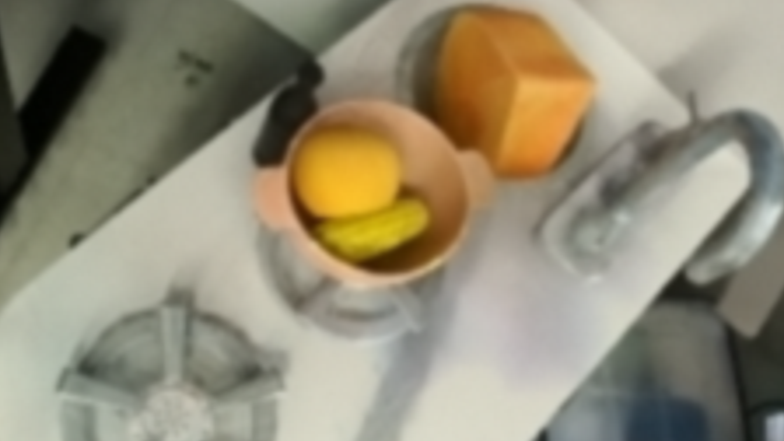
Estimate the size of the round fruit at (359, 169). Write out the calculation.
Real size ≈ 6.6 cm
Opposite edges: (294, 169), (402, 169)
Size in the image = 402 - 294 = 108 px
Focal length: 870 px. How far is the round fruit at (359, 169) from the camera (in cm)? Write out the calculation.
Distance from the camera = focal length · real size / size in the image = 870 · 6.6 / 108 = 53.2 cm
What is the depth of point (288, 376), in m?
0.564
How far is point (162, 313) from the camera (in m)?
0.534
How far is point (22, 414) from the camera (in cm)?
52.2
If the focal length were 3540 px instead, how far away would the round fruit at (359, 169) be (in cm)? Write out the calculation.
Distance from the camera = focal length · real size / size in the image = 3540 · 6.6 / 108 = 216.3 cm
